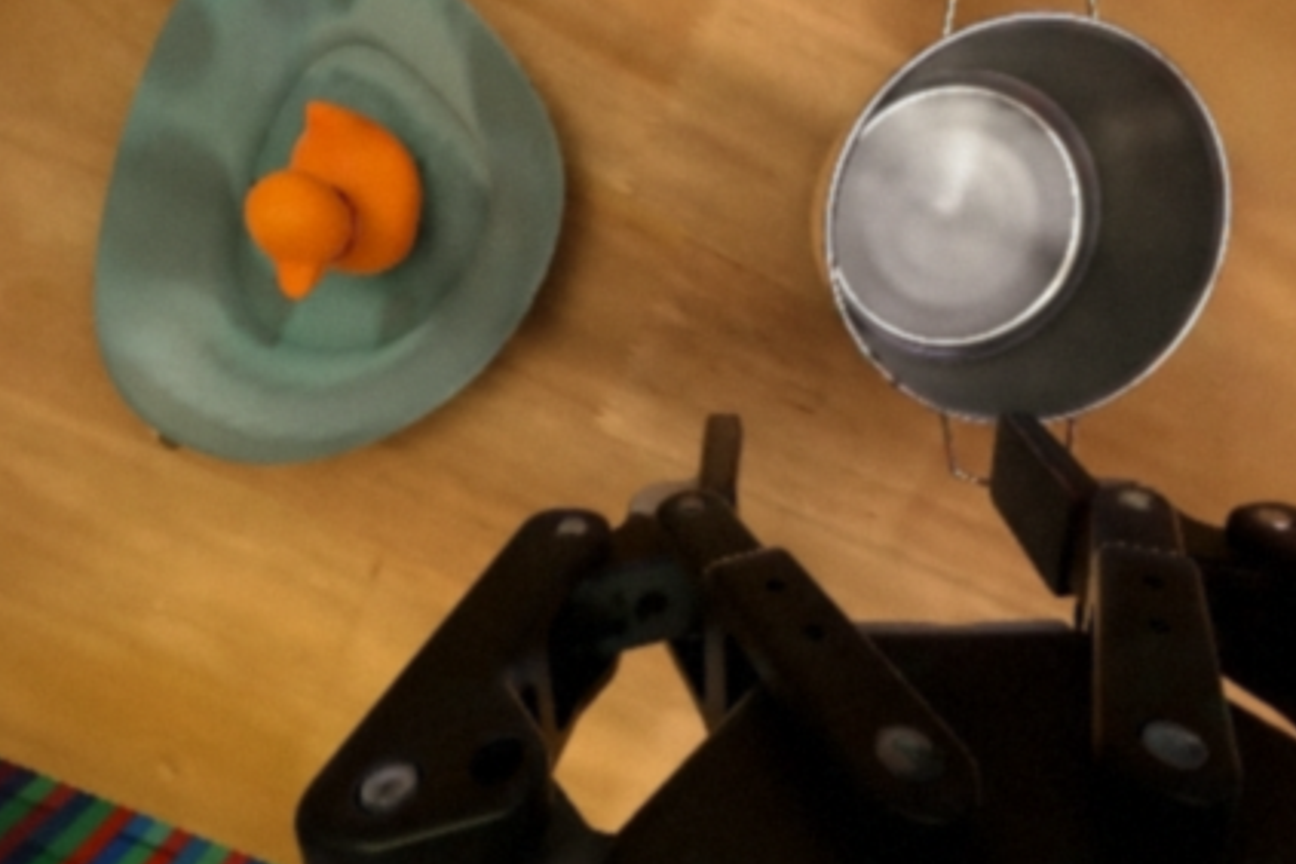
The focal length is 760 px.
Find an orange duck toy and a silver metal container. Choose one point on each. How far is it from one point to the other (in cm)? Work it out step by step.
Orange duck toy: pixel (363, 203), depth ≈ 21.8 cm
Silver metal container: pixel (1110, 222), depth ≈ 23.1 cm
Gap in the image plane ≈ 22.0 cm
Depth gap = 23.1 − 21.8 = 1.3 cm
Straight-line distance = √(gap in the image plane² + depth gap²) = √(22.0² + 1.3²) = 22.0 cm
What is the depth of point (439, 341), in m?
0.240
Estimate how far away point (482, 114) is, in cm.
22.6
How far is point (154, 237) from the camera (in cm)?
23.1
